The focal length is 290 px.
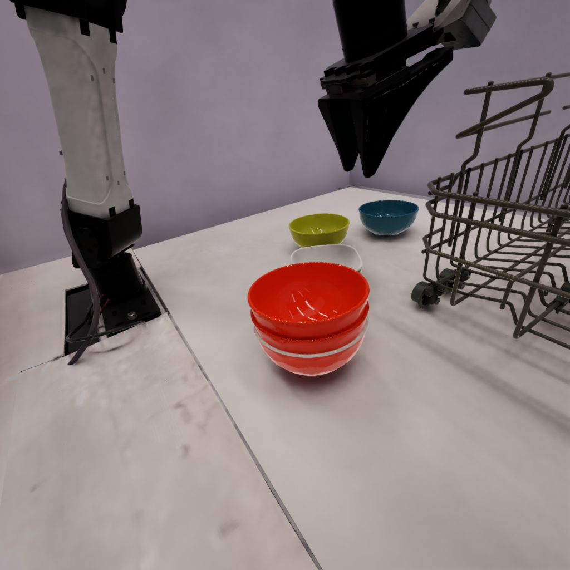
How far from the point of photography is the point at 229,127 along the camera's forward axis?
74.6 centimetres

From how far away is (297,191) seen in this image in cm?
93.5

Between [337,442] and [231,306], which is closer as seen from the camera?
[337,442]

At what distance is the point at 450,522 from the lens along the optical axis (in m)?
0.19

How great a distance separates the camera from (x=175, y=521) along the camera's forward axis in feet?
0.66

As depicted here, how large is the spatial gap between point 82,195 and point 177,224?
0.41m

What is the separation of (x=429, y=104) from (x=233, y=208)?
0.57m

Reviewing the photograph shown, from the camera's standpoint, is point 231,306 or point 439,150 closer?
point 231,306

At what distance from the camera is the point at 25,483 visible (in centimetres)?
23.1

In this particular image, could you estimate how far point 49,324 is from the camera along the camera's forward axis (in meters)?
0.43

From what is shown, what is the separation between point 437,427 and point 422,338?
112mm

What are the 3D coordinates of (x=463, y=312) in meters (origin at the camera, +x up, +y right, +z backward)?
(-0.034, 0.223, -0.366)

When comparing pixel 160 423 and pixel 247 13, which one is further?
pixel 247 13

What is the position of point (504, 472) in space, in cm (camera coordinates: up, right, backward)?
(-13.4, 15.7, -21.0)

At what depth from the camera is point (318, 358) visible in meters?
0.25

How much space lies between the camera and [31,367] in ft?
1.14

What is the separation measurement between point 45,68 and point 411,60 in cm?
78.3

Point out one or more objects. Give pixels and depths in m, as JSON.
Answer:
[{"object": "blue bowl", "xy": [387, 211], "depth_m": 0.638}, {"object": "grey dish rack", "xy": [421, 295], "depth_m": 0.363}, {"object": "red-white bowl", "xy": [311, 368], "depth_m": 0.257}, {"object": "red bowl", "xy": [313, 347], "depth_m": 0.240}]
